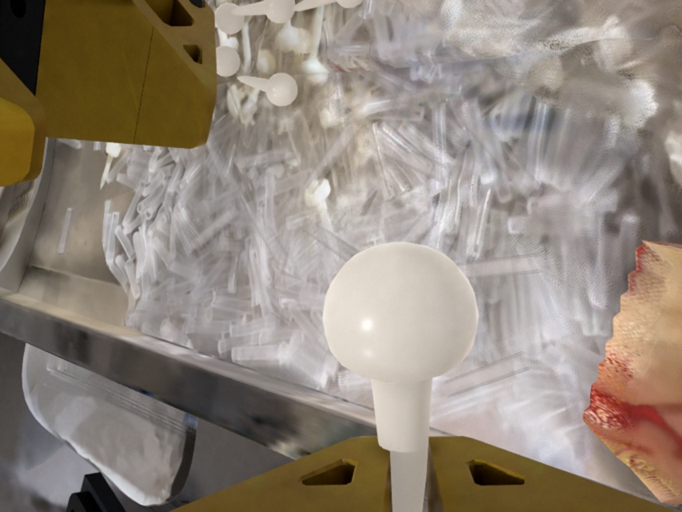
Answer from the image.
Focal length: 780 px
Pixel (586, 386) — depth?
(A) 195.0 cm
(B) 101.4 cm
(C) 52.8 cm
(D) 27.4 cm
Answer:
D
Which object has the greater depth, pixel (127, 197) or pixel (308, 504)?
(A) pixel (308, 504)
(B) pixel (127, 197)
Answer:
B
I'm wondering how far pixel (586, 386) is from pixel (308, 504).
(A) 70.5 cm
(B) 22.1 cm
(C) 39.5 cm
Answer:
B
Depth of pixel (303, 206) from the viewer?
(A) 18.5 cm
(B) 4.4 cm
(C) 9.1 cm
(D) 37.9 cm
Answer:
D
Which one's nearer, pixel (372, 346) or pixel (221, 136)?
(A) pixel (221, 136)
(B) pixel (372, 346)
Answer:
B
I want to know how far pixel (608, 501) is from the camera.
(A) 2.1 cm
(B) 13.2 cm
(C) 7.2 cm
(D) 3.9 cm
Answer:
C
